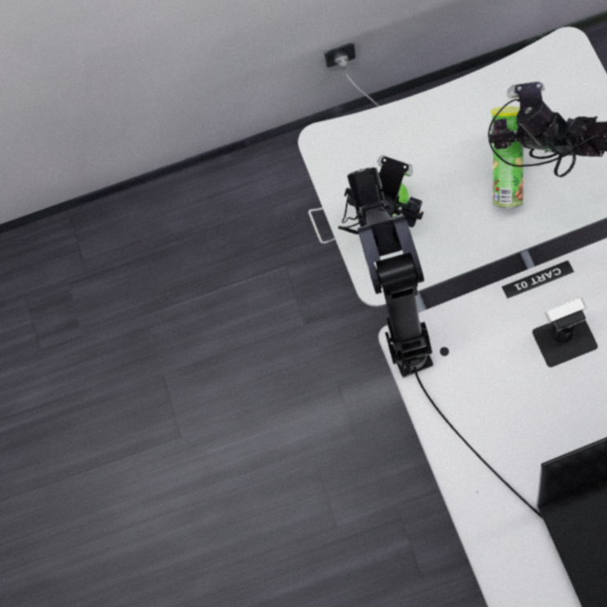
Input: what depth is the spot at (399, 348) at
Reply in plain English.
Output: That's 1.75 meters.
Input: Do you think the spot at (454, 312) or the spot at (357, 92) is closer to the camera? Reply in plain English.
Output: Should be the spot at (454, 312).
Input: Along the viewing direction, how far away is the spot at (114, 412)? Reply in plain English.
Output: About 2.68 meters.
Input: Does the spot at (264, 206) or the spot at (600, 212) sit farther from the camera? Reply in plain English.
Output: Probably the spot at (264, 206).
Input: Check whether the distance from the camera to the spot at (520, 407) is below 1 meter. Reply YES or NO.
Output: NO
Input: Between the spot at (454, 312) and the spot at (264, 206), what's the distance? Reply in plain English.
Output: Somewhere around 1.05 meters.
